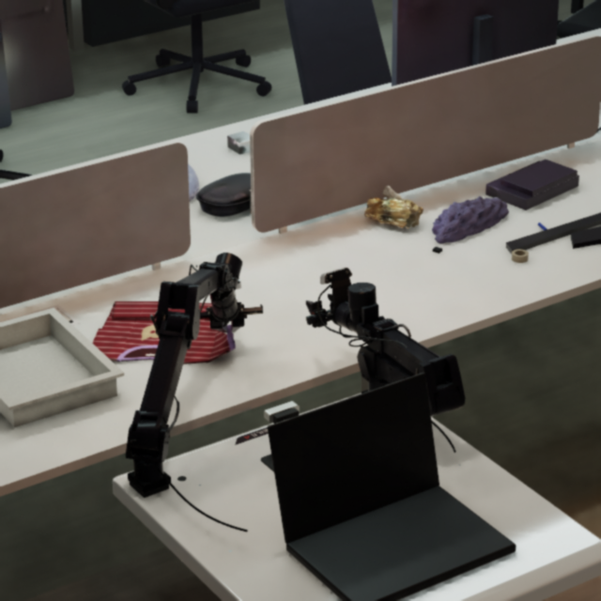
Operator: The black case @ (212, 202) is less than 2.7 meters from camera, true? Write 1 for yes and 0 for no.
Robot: 0
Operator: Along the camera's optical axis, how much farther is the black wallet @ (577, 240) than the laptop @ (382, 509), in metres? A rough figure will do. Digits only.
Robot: 1.1
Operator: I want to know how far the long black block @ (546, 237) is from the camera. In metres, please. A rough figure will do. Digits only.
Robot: 5.0
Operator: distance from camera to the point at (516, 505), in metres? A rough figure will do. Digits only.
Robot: 3.9
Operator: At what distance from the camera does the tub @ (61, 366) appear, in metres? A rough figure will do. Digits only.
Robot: 4.4
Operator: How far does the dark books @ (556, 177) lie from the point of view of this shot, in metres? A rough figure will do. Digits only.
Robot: 5.2
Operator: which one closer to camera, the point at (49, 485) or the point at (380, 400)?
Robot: point at (380, 400)
